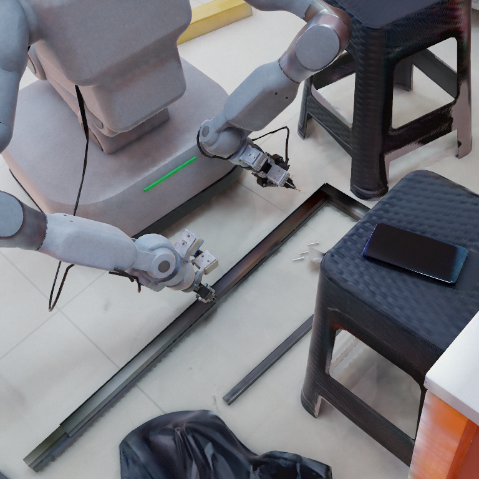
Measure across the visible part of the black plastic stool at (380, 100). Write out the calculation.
Physical span ≈ 45.1 cm
Edges: (301, 100), (471, 100)
Span in pixels = 471 - 301 = 170 px
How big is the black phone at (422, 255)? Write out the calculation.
Physical span ≈ 14.4 cm
Edges: (369, 238), (462, 268)
Span in pixels = √((462 - 369)² + (268 - 238)²) = 98 px
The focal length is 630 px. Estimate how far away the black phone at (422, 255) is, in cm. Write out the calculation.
Distance from the camera = focal length × physical span / span in pixels = 630 × 14.4 / 98 = 92.6 cm
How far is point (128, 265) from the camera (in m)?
1.199
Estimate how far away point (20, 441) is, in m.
1.413
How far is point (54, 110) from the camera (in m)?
1.706
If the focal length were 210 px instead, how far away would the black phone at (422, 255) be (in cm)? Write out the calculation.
Distance from the camera = focal length × physical span / span in pixels = 210 × 14.4 / 98 = 30.9 cm
